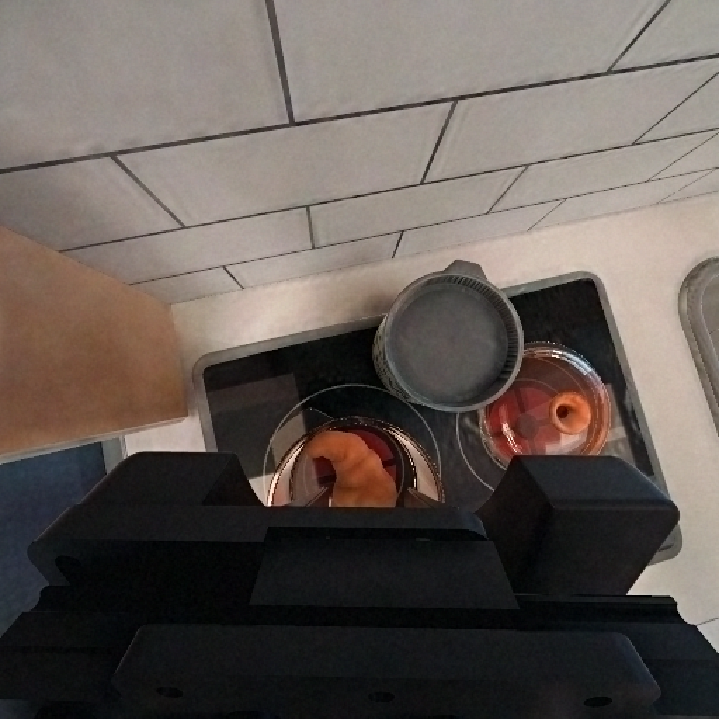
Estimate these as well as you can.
Point x=191, y=148 — depth in centimeters? Tell me briefly. Close to 8.2 centimeters.
Estimate the distance from the camera to point x=711, y=495. Give it in centimeters. Answer in a sentence. I'd estimate 19.5 centimeters.
Is point x=416, y=226 farther from the camera than point x=677, y=207, or is it the other way around? Answer in a sentence. It's point x=677, y=207.
Distance of point x=82, y=458 from the lens in centimeters? Tell me briefly. 30.0 centimeters, roughly.
Tell me if point x=638, y=218 is beyond 10 centimeters from the camera. (Y/N) Y
How far does point x=104, y=97 lie from the point of view of this shot in centimeters? Answer in a sentence. Its depth is about 6.5 centimeters.
